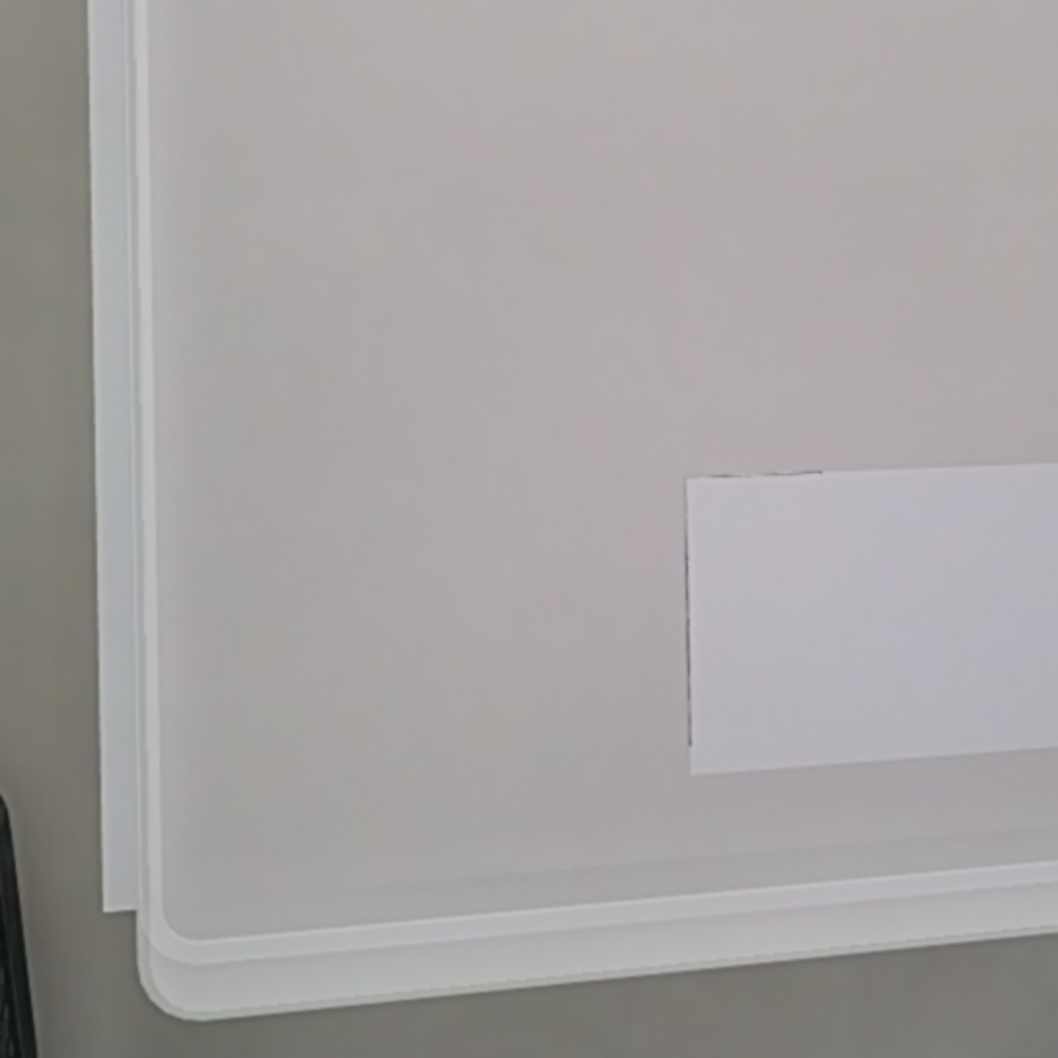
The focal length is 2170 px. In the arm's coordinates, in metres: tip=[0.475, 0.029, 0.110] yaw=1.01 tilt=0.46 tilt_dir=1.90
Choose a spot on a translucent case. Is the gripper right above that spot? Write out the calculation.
Translucent case: at (840, 30)
Spot straight below the gripper: (752, 818)
Error right in the picture: about 0.006 m
Error up in the picture: about 0.054 m
Picture right, in the arm's axes = (cos(yaw), sin(yaw)) = (cos(1.01), sin(1.01)) = (0.532, 0.847)
Picture up, in the arm's axes = (-sin(yaw), cos(yaw)) = (-0.847, 0.532)
Move = error right * picture right + error up * picture up = 0.006 * (0.532, 0.847) + 0.054 * (-0.847, 0.532) = (-0.043, 0.034) m
Target = tip + move = (0.475, 0.029) + (-0.043, 0.034) = (0.432, 0.063) m
Length of the move = sqrt((-0.043)^2 + 0.034^2) = 0.055 m
Lined up (within 0.02 m)? 0.055 >= 0.02, so no
